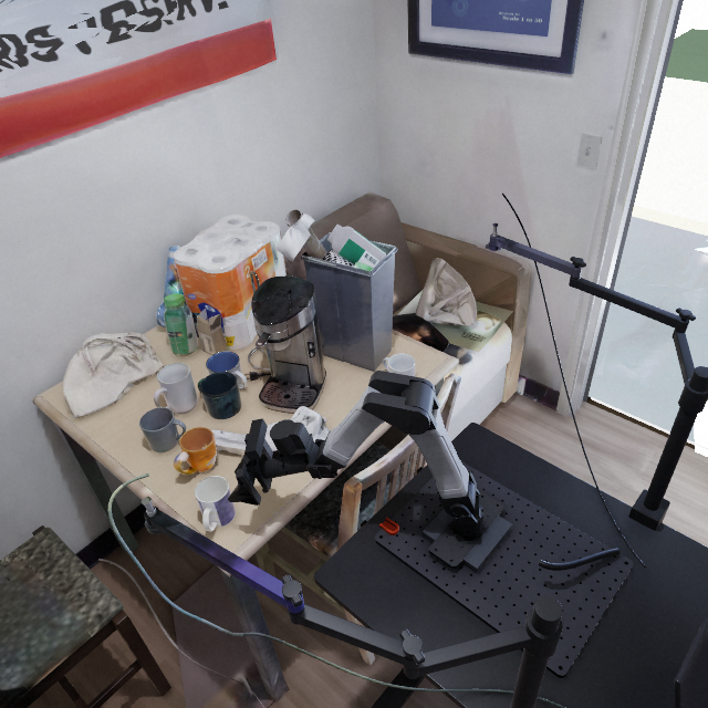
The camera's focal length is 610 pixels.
1. What's the distance from my viewpoint to the coffeemaker near (285, 295) (feet)?
5
2. Can you tell how far the grey mug near (155, 425) is from the camera (feet)?
5
3. Measure the cream cloth bag near (114, 356) for me, longest side. (Unit: feet)
1
